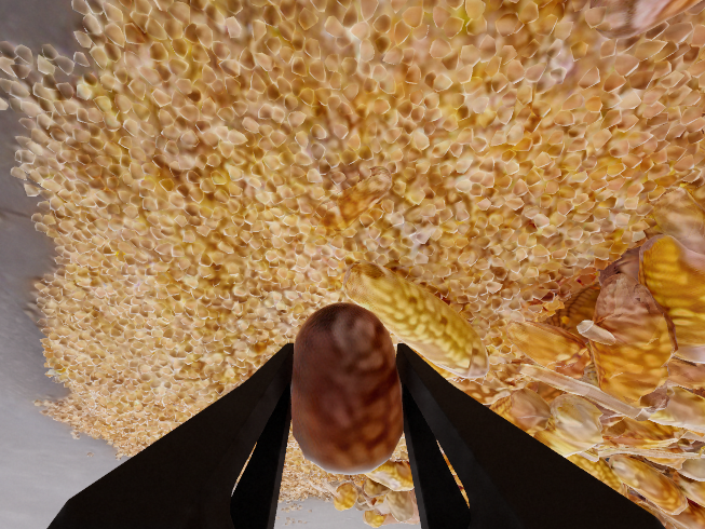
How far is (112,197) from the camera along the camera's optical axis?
0.149 m

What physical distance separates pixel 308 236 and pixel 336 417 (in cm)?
10.9

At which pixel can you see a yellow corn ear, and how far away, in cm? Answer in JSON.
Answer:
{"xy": [408, 302], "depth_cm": 16.1}

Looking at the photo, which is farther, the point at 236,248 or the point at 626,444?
the point at 626,444

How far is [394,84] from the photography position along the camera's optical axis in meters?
0.138

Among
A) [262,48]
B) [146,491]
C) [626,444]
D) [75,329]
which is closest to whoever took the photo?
[146,491]

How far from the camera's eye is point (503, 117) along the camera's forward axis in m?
0.140

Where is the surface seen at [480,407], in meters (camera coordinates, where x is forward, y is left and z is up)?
(0.069, -0.028, -0.032)

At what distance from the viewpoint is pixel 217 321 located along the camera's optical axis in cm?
18.9

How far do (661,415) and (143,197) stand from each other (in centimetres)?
35.7

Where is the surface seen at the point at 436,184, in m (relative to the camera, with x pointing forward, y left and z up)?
(0.162, -0.044, 0.043)

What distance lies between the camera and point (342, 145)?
143mm

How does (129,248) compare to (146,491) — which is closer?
(146,491)

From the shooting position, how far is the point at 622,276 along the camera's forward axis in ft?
0.564

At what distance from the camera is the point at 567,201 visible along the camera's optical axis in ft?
0.557

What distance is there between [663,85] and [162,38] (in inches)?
8.69

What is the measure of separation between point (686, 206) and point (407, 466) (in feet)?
1.160

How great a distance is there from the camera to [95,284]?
0.191m
